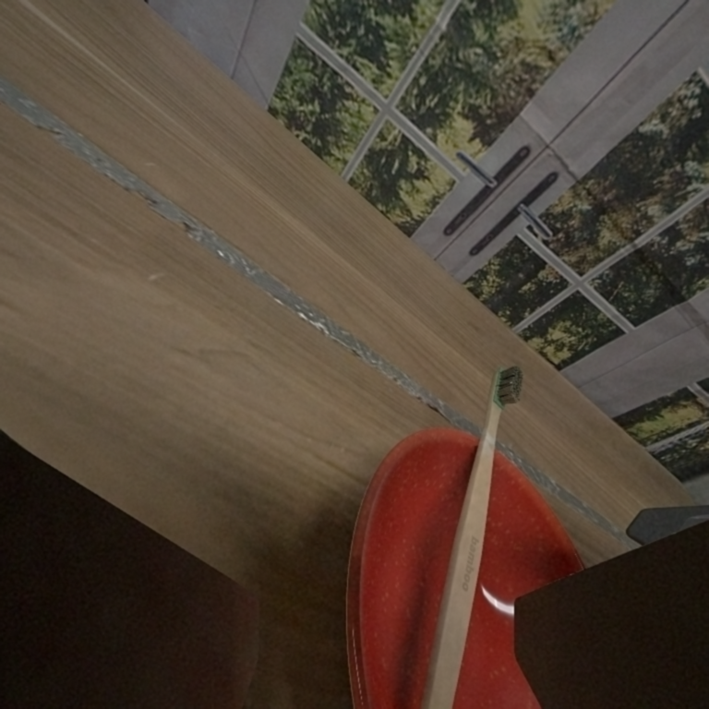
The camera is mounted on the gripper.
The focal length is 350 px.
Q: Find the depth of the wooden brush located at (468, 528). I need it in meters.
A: 0.162
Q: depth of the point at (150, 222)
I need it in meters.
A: 0.209
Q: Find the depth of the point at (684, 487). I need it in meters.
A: 0.646
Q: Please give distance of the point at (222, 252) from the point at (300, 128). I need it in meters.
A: 0.282
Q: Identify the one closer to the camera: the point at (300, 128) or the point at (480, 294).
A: point at (300, 128)
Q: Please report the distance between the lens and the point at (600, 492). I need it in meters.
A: 0.399
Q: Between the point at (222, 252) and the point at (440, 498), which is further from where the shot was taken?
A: point at (222, 252)
